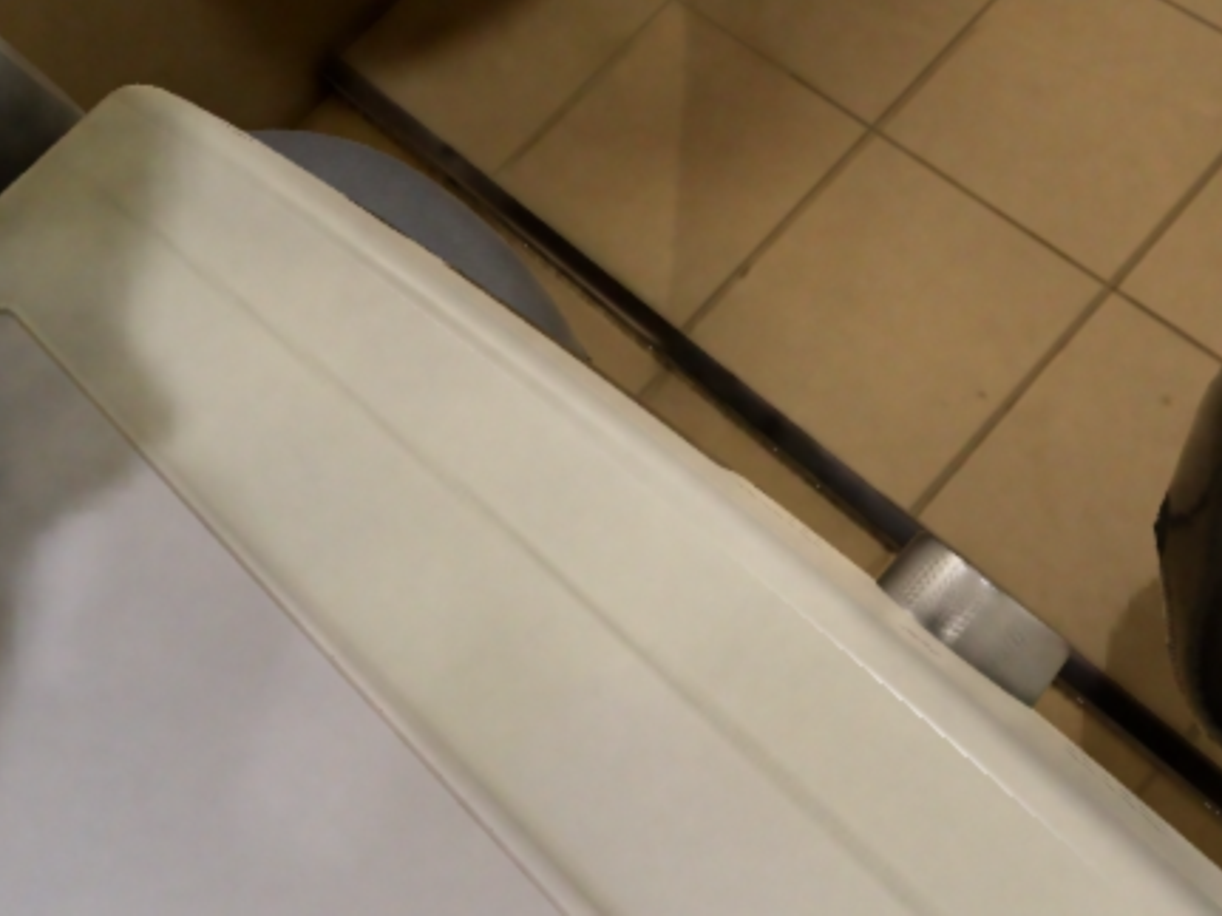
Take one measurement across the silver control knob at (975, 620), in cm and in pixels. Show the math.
True size ≈ 5.1 cm
Edge pixels: (896, 558), (1052, 680)
Apparent size = √((1052 - 896)² + (680 - 558)²) = 198 px
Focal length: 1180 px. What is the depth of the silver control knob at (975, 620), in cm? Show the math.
Depth = focal length · true size / apparent size = 1180 · 5.1 / 198 = 30.4 cm
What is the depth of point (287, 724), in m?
0.280
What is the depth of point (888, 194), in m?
1.207
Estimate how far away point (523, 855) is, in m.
0.258
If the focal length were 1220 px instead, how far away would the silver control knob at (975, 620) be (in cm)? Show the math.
Depth = focal length · true size / apparent size = 1220 · 5.1 / 198 = 31.4 cm
